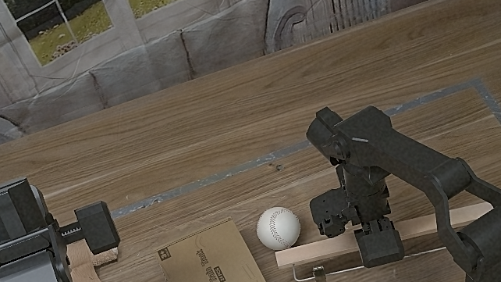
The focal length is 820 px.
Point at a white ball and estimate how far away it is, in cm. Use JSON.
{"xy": [281, 234], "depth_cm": 135.9}
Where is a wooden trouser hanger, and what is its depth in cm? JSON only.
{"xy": [300, 251], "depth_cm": 130.5}
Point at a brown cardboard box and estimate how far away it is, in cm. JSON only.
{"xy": [202, 256], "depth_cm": 134.1}
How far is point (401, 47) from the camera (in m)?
1.649
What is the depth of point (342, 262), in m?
1.385
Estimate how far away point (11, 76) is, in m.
1.481
